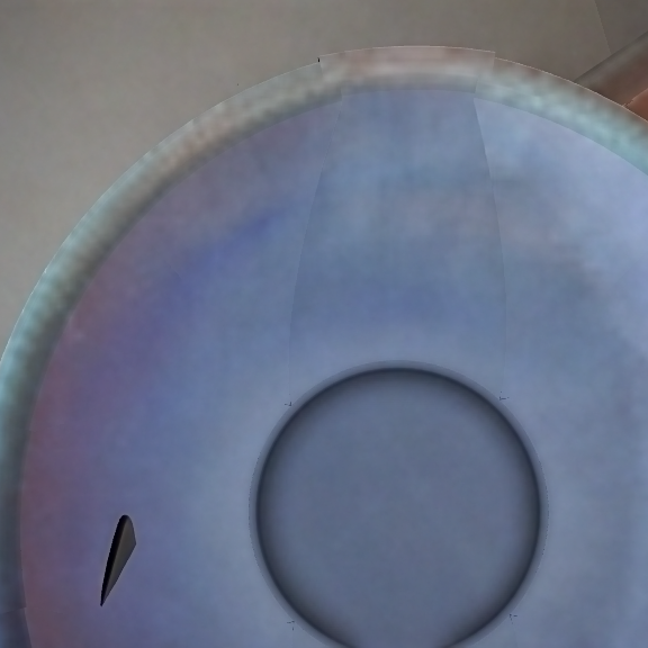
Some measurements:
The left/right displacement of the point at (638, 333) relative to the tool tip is 2.8 cm right.
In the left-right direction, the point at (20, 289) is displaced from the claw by 9.4 cm left.
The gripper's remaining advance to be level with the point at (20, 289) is 12.3 cm.
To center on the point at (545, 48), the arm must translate right.
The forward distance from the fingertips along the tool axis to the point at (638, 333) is 0.7 cm.
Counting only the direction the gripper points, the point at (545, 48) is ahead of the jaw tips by 16.4 cm.
